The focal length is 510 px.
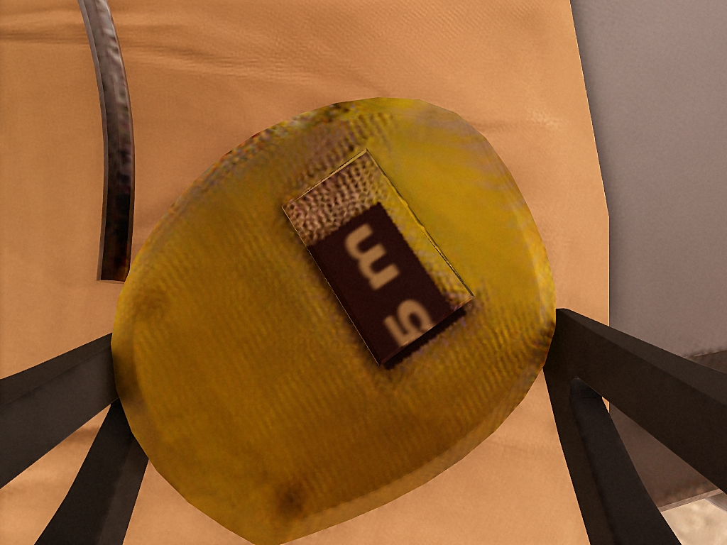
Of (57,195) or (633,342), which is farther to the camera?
(57,195)

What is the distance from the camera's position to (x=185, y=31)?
16.5cm

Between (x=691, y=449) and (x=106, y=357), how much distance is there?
8.5 centimetres

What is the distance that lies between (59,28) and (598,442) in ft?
0.620

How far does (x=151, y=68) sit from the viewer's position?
0.163 meters

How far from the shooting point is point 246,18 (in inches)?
6.55

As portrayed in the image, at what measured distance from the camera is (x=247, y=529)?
85 mm

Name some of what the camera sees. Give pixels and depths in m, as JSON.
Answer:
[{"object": "yellow tape measure", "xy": [315, 390], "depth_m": 0.086}]

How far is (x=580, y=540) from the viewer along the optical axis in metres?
0.149

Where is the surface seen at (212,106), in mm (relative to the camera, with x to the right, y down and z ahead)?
(-47, -52, 162)

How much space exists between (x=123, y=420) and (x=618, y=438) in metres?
0.090

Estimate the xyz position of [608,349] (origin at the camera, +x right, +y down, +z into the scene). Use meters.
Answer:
(0.038, 0.012, 0.081)

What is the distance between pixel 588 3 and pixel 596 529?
0.171m

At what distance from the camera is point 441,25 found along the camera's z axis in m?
0.169

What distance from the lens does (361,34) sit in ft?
0.549

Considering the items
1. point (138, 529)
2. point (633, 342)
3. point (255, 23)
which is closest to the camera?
point (633, 342)

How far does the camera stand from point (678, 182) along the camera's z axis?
0.573ft

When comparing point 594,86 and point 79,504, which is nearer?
point 79,504
